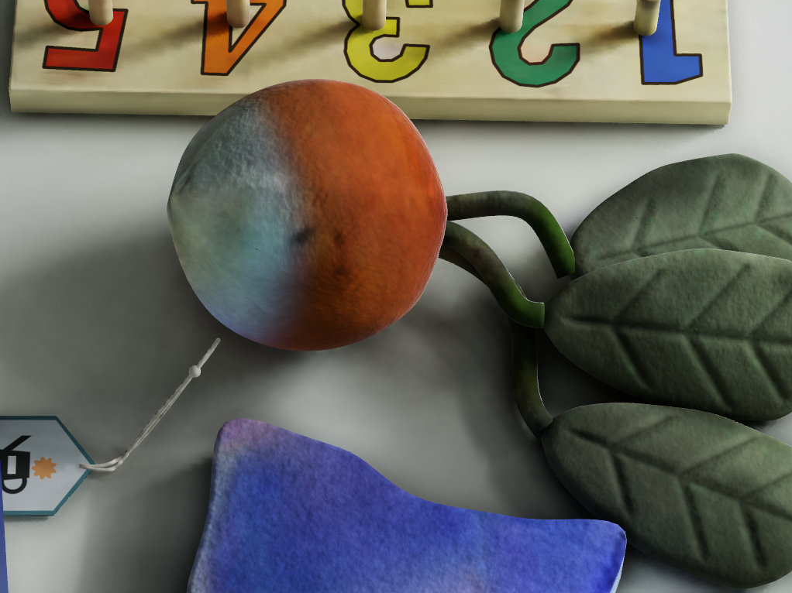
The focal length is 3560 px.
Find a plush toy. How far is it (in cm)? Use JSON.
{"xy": [324, 191], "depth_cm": 96.3}
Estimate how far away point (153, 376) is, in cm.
101.1
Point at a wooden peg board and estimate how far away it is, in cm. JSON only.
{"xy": [135, 11], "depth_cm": 106.1}
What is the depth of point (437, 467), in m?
0.999
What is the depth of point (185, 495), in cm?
99.1
